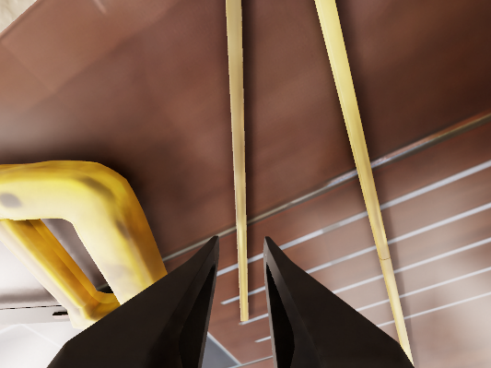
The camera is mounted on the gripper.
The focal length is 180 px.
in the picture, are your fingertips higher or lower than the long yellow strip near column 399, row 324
higher
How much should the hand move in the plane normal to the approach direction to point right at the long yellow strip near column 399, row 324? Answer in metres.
0.147 to the right, 0.111 down
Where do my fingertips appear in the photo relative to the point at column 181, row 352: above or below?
above
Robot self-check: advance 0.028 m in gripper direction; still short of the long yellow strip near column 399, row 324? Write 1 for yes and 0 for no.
0
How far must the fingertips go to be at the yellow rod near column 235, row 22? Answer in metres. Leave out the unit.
0.115
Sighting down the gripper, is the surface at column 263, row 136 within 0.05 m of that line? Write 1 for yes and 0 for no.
0
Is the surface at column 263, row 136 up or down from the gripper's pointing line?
up
